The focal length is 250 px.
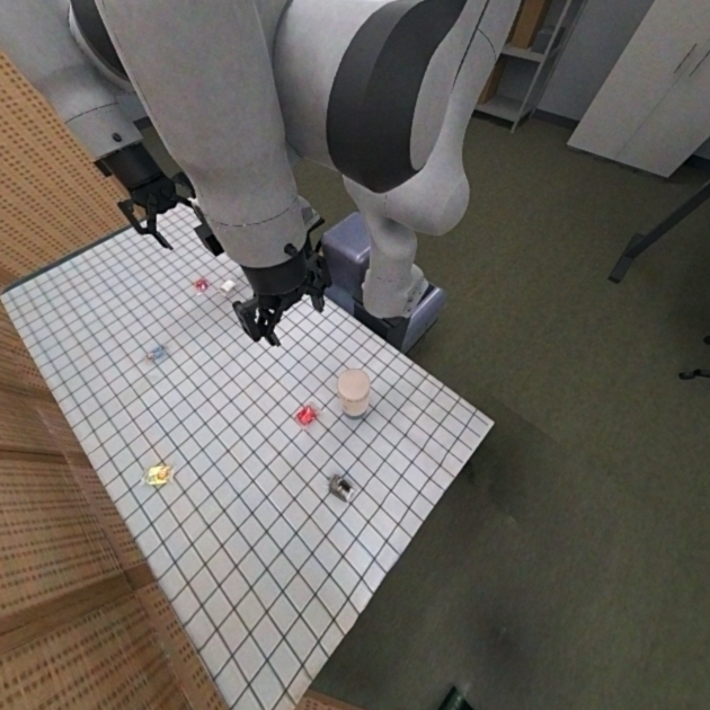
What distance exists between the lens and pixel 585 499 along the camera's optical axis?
1.15 metres

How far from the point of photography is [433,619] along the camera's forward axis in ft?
3.19

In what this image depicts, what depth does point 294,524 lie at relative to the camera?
1.695 ft

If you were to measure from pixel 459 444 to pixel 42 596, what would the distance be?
101.7 cm

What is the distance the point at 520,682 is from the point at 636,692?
40.3 centimetres

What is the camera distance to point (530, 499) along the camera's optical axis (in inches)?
45.34

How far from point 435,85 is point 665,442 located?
6.470 ft

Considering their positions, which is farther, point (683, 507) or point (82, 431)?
point (683, 507)

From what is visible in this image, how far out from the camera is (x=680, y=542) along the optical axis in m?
1.07

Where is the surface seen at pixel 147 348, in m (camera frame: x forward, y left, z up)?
(0.712, 0.594, 0.017)

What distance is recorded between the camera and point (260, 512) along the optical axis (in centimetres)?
52.7

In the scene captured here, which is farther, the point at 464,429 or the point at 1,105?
the point at 1,105

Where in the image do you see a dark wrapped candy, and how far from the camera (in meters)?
(348,490), 0.539 meters

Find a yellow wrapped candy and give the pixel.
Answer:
[168, 475]

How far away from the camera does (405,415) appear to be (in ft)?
2.03

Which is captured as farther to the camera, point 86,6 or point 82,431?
point 82,431

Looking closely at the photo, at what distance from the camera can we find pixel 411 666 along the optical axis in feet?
3.00

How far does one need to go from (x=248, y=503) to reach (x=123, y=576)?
1.983 feet

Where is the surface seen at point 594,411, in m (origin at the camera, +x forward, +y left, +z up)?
(1.333, -1.280, -0.306)
